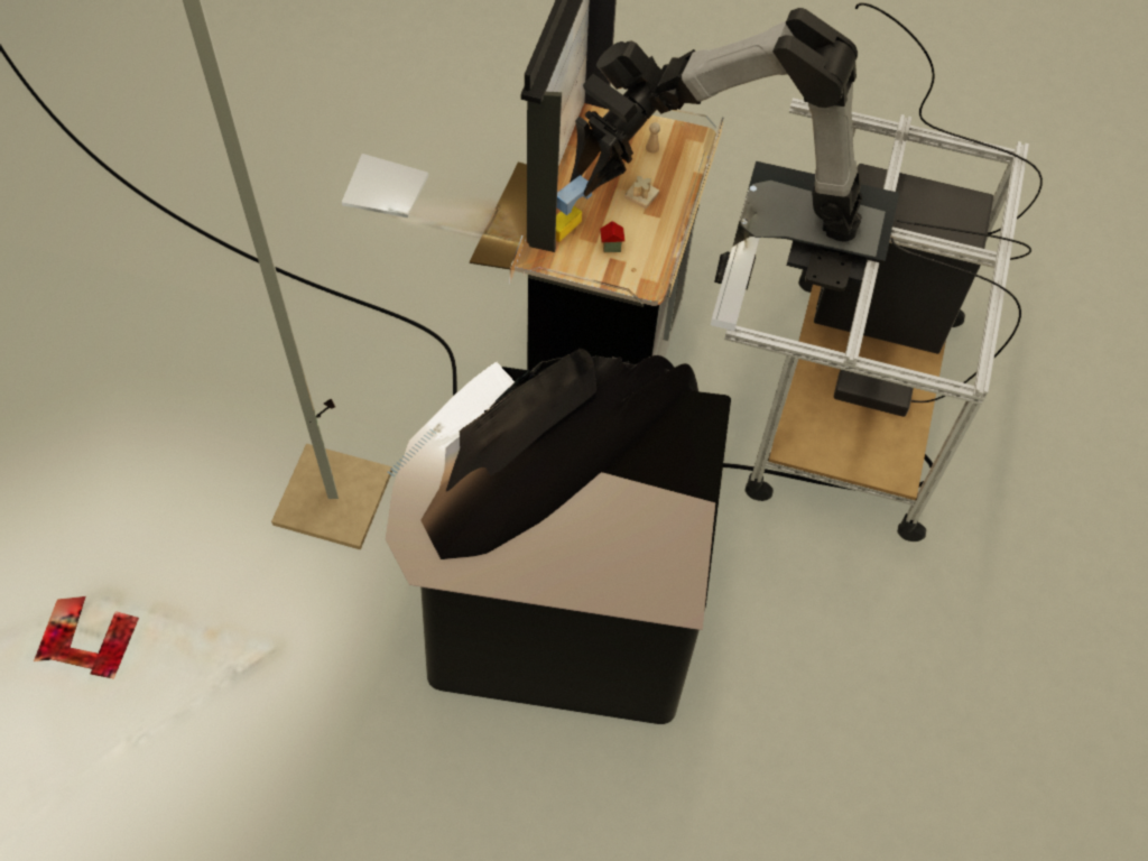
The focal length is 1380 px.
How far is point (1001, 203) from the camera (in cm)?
255.8
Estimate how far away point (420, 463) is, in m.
2.160
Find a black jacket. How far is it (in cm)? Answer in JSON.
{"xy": [501, 466], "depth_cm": 212.7}
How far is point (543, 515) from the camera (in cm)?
211.1
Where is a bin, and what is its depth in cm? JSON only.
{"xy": [605, 641], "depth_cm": 216.0}
